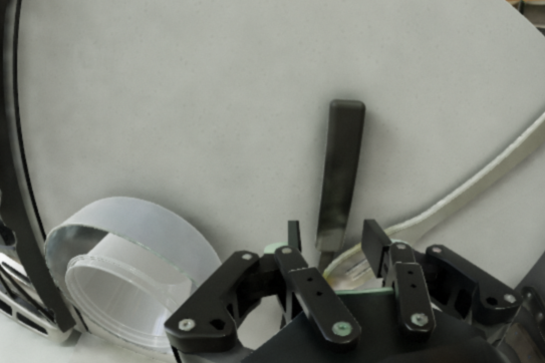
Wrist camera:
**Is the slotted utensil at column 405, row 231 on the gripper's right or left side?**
right

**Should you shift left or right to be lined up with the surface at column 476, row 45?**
right

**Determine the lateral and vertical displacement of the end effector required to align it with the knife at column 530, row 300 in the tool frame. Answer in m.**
right 0.315 metres / down 0.132 metres

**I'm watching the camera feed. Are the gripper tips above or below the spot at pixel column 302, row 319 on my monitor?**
above

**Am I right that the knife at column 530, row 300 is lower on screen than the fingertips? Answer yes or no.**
yes

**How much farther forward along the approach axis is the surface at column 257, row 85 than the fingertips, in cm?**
2.1 centimetres

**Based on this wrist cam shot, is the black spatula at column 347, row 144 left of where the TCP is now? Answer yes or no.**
no

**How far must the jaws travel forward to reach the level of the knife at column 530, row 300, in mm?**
25 millimetres

